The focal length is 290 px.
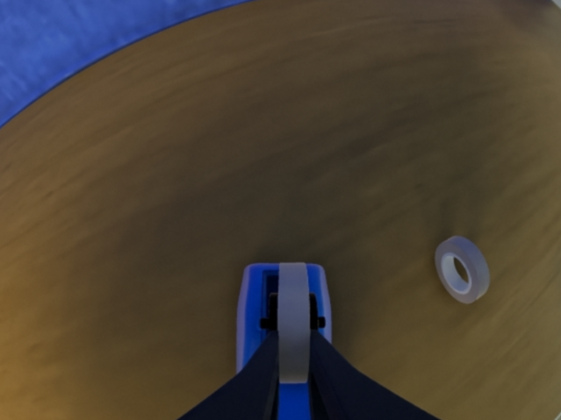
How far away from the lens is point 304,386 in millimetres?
135

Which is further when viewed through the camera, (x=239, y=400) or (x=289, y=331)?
(x=289, y=331)

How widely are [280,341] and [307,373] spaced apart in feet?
0.054

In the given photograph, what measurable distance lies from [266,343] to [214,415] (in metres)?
0.039

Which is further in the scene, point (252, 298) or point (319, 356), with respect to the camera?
point (252, 298)

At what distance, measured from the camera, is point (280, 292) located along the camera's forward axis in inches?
3.66

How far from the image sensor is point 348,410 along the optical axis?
1.61 inches

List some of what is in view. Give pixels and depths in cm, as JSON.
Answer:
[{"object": "white tape roll", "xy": [298, 352], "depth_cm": 8.5}]

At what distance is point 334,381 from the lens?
5.3 centimetres

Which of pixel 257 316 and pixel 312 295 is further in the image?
pixel 257 316

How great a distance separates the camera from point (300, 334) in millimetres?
86

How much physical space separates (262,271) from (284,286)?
6.1 centimetres

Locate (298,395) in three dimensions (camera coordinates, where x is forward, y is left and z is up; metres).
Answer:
(0.131, -0.009, -0.098)

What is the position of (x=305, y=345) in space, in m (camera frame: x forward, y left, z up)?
(0.085, -0.008, -0.043)

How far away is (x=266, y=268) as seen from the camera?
15.7cm

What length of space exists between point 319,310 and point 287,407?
0.054m

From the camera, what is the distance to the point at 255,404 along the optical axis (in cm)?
4.4

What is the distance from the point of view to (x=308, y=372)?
0.286 ft
